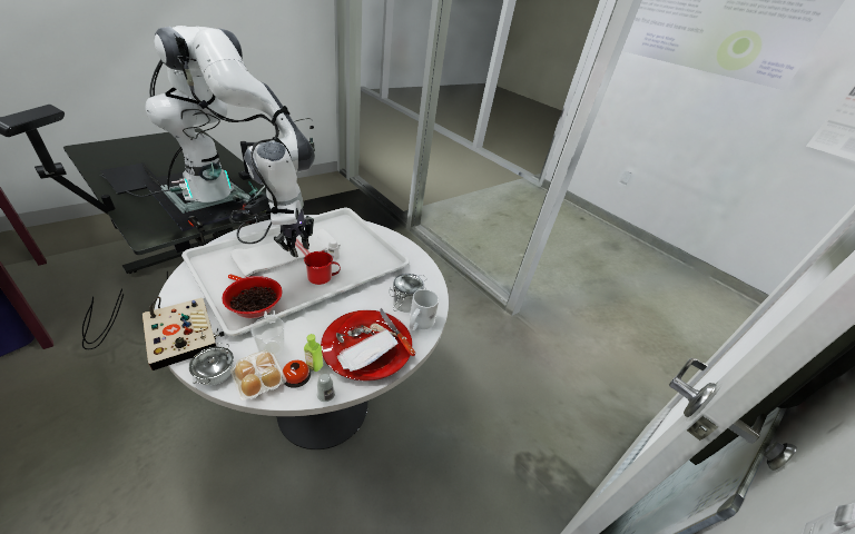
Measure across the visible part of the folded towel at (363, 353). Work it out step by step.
True size ~ 16.1 cm
Endpoints: (342, 364), (394, 337)
Size in pixels = sqrt((394 - 342)**2 + (364 - 337)**2) = 59 px
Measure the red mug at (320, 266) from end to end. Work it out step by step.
True size ~ 10.9 cm
Endpoints: (306, 270), (339, 263)
Size in pixels = sqrt((339 - 306)**2 + (270 - 263)**2) = 34 px
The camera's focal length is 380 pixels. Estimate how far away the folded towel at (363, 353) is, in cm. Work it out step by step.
Distance from the camera = focal length * true size / size in pixels = 380 * 16.1 / 59 = 103.7 cm
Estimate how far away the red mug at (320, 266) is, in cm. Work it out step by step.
Distance from the camera = focal length * true size / size in pixels = 380 * 10.9 / 34 = 121.8 cm
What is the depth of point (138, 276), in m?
2.190
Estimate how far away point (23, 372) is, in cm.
165.3
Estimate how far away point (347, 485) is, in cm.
146.8
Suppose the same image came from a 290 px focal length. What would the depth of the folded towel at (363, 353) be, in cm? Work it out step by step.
Distance from the camera = focal length * true size / size in pixels = 290 * 16.1 / 59 = 79.1 cm
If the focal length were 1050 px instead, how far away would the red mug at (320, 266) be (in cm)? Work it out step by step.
Distance from the camera = focal length * true size / size in pixels = 1050 * 10.9 / 34 = 336.6 cm
